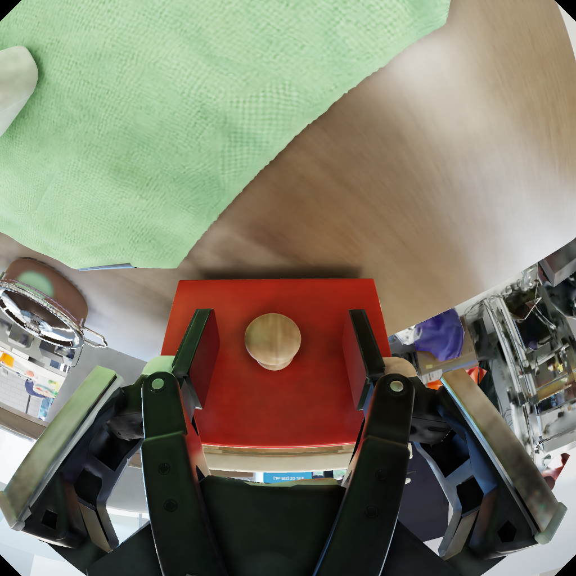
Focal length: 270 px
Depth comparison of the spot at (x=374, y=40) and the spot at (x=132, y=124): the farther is the spot at (x=132, y=124).
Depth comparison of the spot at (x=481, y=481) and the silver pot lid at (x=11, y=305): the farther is the silver pot lid at (x=11, y=305).
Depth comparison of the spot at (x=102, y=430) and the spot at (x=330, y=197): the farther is the spot at (x=330, y=197).
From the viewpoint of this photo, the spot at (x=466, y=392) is 6.1 centimetres away.
